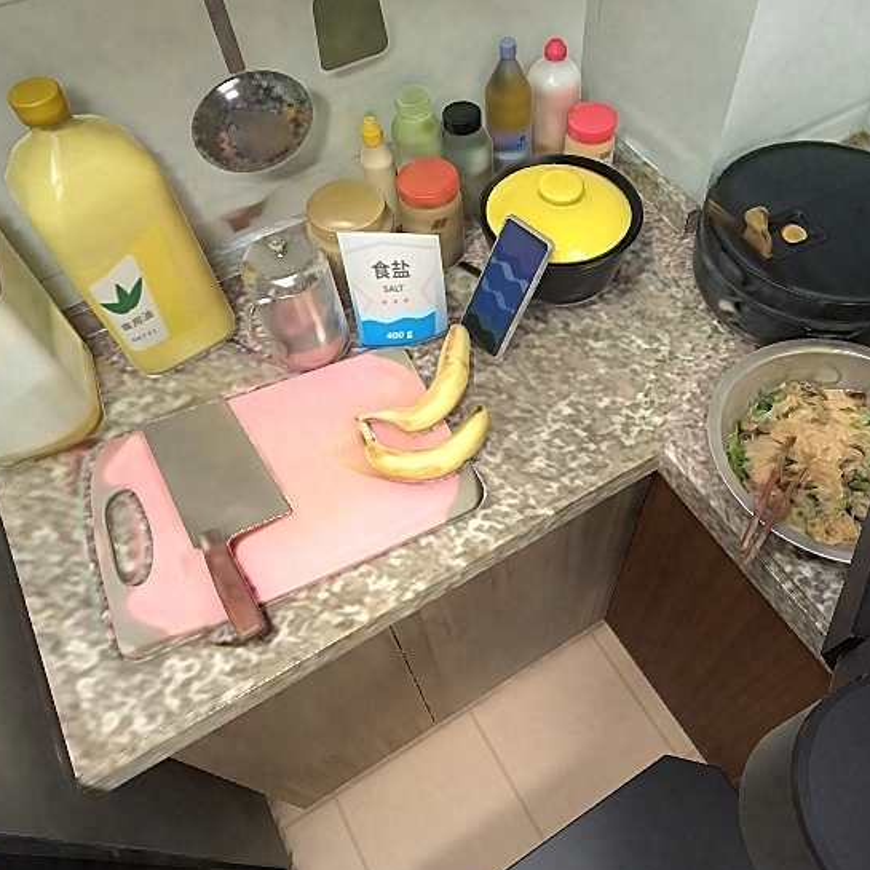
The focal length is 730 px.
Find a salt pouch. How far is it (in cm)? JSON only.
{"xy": [407, 289], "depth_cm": 89.7}
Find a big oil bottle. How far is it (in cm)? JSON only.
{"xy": [131, 203], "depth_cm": 75.9}
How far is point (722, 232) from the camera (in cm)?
88.4
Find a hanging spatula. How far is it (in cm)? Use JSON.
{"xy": [342, 0], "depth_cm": 83.8}
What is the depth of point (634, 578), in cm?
122.2
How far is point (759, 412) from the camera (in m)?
0.867
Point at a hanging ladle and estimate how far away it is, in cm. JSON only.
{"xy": [229, 126], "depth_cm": 86.5}
